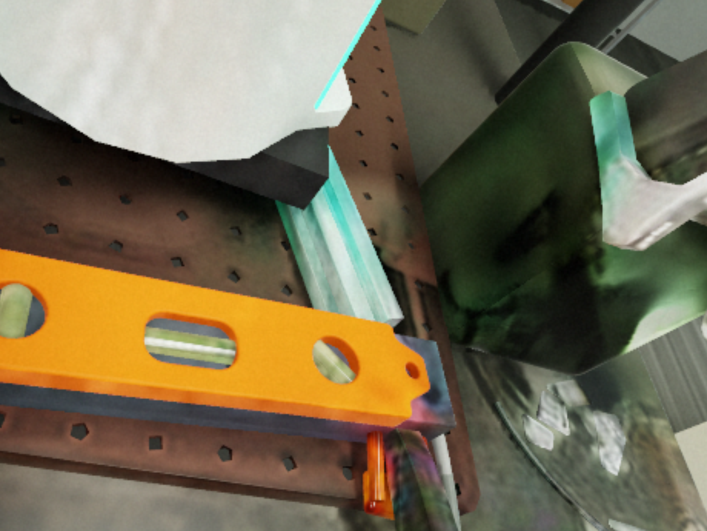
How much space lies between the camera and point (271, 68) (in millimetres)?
213

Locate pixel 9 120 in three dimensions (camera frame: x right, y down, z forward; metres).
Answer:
(-0.146, -0.061, 0.244)

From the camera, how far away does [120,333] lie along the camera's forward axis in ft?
0.612

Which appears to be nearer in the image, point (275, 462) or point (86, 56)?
point (86, 56)

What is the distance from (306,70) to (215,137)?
4.3 centimetres

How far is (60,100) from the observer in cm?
19.6

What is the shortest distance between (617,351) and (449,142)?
183 millimetres

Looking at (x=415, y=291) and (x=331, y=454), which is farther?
(x=415, y=291)

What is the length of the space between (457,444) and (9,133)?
23.2 centimetres

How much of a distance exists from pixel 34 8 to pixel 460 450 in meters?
0.237

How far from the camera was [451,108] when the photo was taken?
18.61 inches

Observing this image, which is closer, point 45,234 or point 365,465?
point 45,234

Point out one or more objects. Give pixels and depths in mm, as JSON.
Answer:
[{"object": "orange slab", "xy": [0, 339], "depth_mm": 166}]

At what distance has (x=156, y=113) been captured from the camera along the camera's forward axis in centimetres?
20.2

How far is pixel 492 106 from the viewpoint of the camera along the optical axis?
1.674 feet

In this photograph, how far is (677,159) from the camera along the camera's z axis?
224 mm

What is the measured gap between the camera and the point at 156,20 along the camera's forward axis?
17.9 cm

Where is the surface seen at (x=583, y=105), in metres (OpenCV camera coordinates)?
(0.098, -0.069, 0.276)
